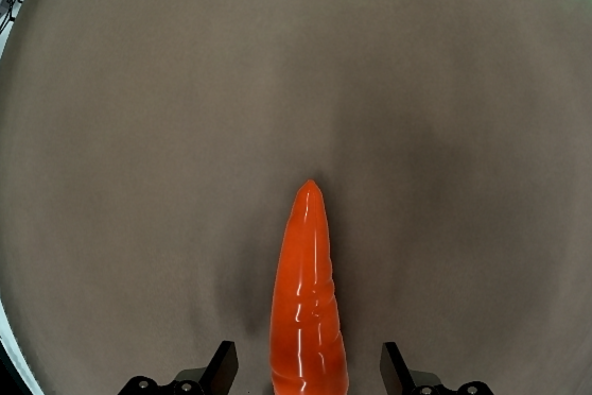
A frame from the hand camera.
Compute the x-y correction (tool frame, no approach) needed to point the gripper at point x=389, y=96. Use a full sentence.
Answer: In the wrist camera view, aligning the jaws with point x=389, y=96 takes a move of 0.045 m right and 0.142 m up.
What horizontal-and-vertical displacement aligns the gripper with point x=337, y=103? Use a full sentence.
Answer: Depth aside, aligning with point x=337, y=103 needs a move of 0.016 m right and 0.136 m up.
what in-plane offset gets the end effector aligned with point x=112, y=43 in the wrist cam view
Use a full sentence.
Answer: The lateral and vertical move bringing the gripper in line with point x=112, y=43 is 0.154 m left and 0.201 m up.
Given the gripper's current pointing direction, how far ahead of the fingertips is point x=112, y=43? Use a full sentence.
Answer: The axial distance from the jaws to point x=112, y=43 is 0.010 m.
